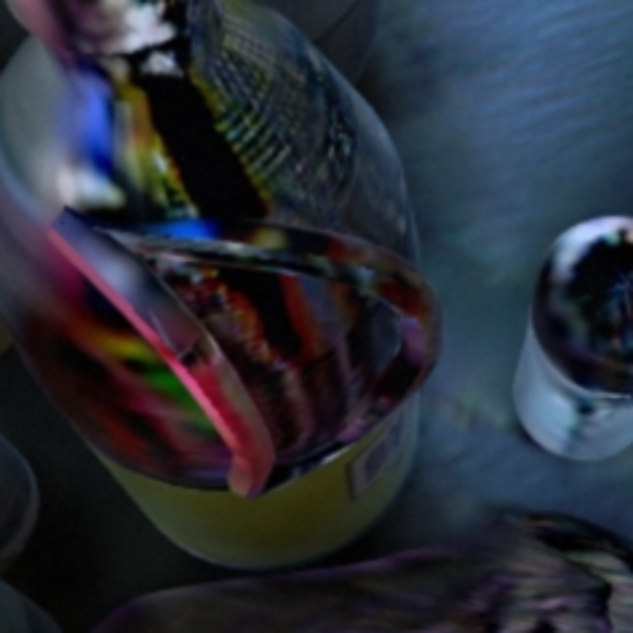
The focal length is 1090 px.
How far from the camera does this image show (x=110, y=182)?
0.24m

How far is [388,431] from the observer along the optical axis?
0.37 m

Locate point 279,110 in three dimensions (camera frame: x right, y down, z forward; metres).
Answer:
(-0.008, -0.046, 0.249)

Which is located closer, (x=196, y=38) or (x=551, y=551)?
(x=196, y=38)

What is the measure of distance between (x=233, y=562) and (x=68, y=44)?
0.26 metres

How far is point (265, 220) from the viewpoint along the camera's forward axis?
0.25 metres

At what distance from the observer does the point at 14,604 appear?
14.93 inches

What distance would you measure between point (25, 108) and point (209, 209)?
4.6cm

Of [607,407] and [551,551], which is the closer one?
[607,407]

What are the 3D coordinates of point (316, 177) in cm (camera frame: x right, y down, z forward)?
(0.0, -3.3, 25.8)

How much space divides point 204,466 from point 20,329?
2.56 inches

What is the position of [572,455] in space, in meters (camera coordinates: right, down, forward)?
(0.107, 0.058, 0.448)

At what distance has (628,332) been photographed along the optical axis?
363 millimetres

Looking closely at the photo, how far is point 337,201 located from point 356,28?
246mm

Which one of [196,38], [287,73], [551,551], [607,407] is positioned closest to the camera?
[196,38]

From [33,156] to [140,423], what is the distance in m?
0.08

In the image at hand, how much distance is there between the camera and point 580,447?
437mm

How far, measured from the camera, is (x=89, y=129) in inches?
9.36

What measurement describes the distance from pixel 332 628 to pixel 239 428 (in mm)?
178

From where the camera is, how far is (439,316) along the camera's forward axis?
261mm

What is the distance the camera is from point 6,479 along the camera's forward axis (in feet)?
1.39

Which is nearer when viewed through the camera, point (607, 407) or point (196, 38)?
point (196, 38)

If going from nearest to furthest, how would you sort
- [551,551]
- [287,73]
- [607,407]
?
[287,73] → [607,407] → [551,551]
